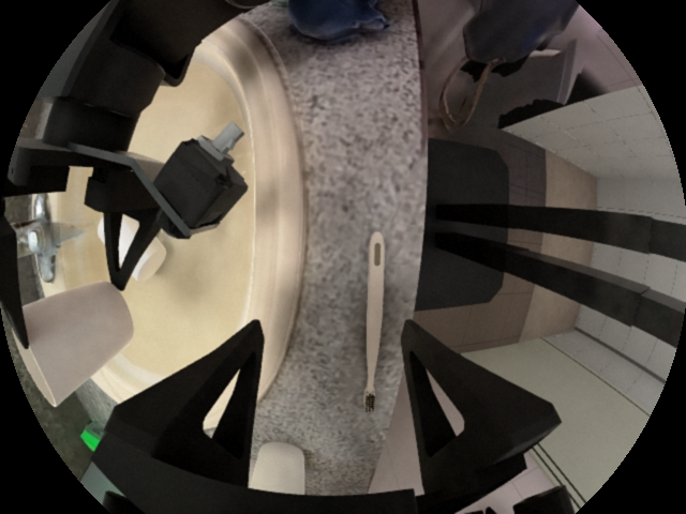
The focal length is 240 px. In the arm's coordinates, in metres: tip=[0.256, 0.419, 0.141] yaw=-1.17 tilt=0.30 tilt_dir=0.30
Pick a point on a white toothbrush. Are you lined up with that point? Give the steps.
White toothbrush: at (374, 308)
Where the gripper would land: (328, 279)
Offset right in the image ≈ 0.037 m
Offset up in the image ≈ -0.022 m
Image right, in the arm's axes = (cos(yaw), sin(yaw)) = (cos(-1.17), sin(-1.17)) = (0.390, -0.921)
Image up, in the arm's axes = (-sin(yaw), cos(yaw)) = (0.921, 0.390)
Move = offset right * image right + offset up * image up = 0.037 * (0.390, -0.921) + (-0.022) * (0.921, 0.390) = (-0.006, -0.043) m
Target = tip + move = (0.256, 0.419) + (-0.006, -0.043) = (0.250, 0.376) m
Length of the move = sqrt((-0.006)^2 + (-0.043)^2) = 0.043 m
Lined up (within 0.02 m)? 0.043 >= 0.02, so no
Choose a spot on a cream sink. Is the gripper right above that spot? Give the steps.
Cream sink: at (274, 168)
Where the gripper would land: (328, 279)
Offset right in the image ≈ -0.041 m
Offset up in the image ≈ 0.087 m
Image right, in the arm's axes = (cos(yaw), sin(yaw)) = (cos(-1.17), sin(-1.17)) = (0.390, -0.921)
Image up, in the arm's axes = (-sin(yaw), cos(yaw)) = (0.921, 0.390)
Move = offset right * image right + offset up * image up = -0.041 * (0.390, -0.921) + 0.087 * (0.921, 0.390) = (0.064, 0.072) m
Target = tip + move = (0.256, 0.419) + (0.064, 0.072) = (0.320, 0.491) m
Length of the move = sqrt(0.064^2 + 0.072^2) = 0.096 m
Lined up (within 0.02 m)? 0.096 >= 0.02, so no
